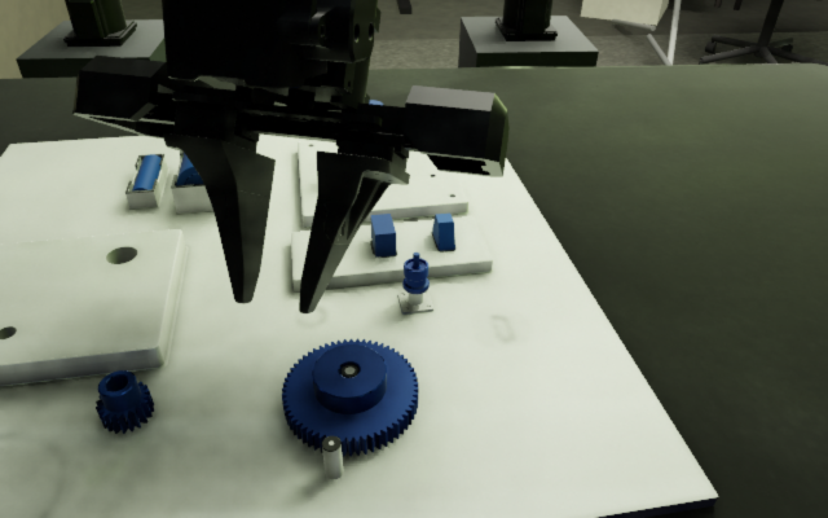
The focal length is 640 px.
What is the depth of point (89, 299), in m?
0.334
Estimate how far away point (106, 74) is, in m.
0.270
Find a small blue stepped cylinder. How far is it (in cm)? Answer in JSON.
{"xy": [410, 284], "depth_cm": 34.2}
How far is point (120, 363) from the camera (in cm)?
30.8
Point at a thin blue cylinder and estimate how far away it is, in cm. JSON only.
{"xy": [153, 167], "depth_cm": 45.0}
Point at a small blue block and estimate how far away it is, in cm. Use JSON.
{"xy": [443, 241], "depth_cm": 37.9}
